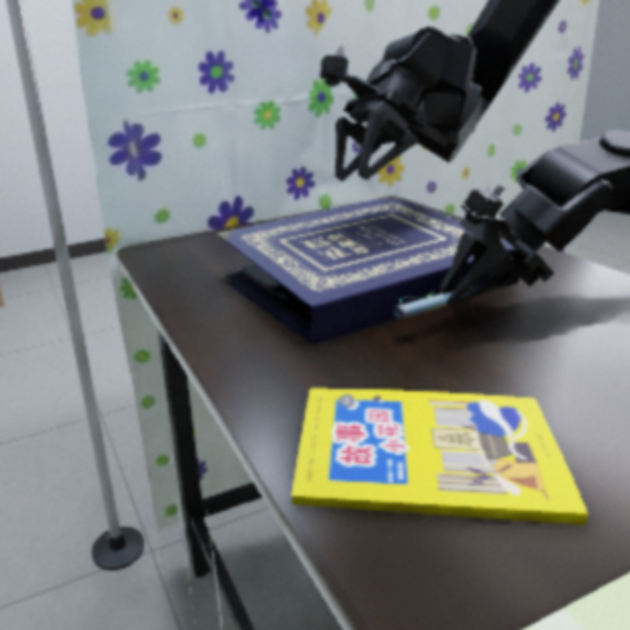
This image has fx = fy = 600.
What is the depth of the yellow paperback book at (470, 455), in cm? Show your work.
True size ≈ 20.5 cm
Endpoints: (301, 443), (565, 462)
Apparent size = sqrt((565 - 301)^2 + (462 - 443)^2) = 265 px
Depth = focal length * true size / apparent size = 600 * 20.5 / 265 = 46.4 cm
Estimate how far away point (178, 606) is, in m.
1.228
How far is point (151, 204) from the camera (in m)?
1.078
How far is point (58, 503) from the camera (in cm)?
153.5
